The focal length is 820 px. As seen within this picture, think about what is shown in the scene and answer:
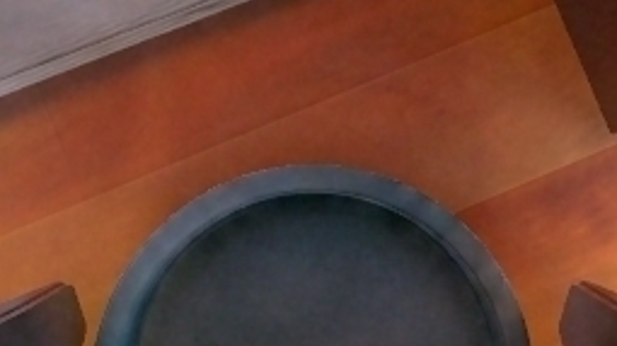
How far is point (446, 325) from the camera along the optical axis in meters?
0.129

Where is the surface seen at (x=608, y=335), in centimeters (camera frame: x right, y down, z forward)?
(3.9, 2.1, 10.7)

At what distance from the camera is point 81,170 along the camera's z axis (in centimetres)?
15.6

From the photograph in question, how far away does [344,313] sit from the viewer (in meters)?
0.129

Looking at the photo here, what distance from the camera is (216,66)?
0.509 feet

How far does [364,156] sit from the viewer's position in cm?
15.5

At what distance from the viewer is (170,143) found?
156 millimetres

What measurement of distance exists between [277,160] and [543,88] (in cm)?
5.3

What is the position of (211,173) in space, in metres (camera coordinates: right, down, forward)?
(-0.018, 0.000, 0.156)

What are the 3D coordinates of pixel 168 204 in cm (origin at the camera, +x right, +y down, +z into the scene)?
(-2.6, 0.6, 15.6)

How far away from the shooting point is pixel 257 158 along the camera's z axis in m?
0.156

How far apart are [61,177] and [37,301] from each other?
4.8 centimetres

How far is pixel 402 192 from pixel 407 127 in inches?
1.39

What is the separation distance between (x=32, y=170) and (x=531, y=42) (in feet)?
0.320

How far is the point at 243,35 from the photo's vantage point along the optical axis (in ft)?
0.509

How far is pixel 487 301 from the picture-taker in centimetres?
12.4

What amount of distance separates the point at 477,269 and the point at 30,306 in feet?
0.205

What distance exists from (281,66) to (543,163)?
0.174 feet
